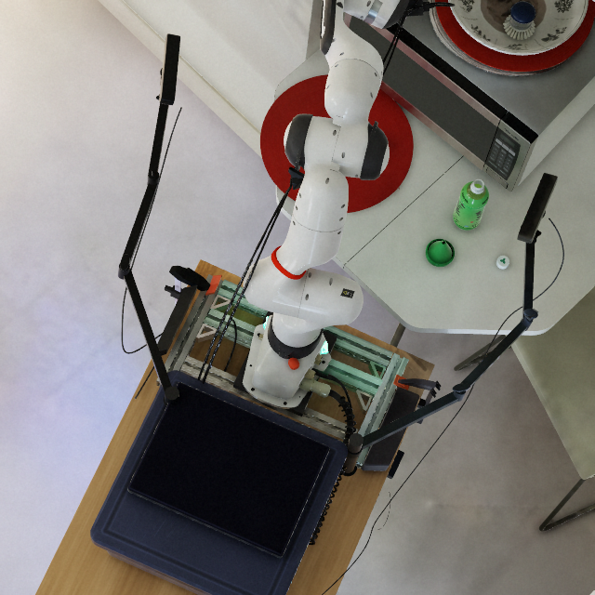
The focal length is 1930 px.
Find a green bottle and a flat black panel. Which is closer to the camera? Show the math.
Green bottle: at (469, 221), depth ≈ 456.2 cm
Flat black panel: at (257, 468), depth ≈ 412.3 cm
Comparison: 412.3 < 456.2
Answer: flat black panel
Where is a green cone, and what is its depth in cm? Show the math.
Pixel: (441, 252)
Edges: (425, 252), (454, 252)
Size in the image = 454 - 425 = 29 px
Physical size ≈ 7.2 cm
Distance from the camera = focal length · physical size / size in the image = 1930 · 7.2 / 29 = 479.2 cm
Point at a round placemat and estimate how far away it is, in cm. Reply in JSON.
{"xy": [446, 39], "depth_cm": 445.1}
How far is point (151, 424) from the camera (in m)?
4.171
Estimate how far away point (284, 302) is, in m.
4.048
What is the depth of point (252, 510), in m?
4.090
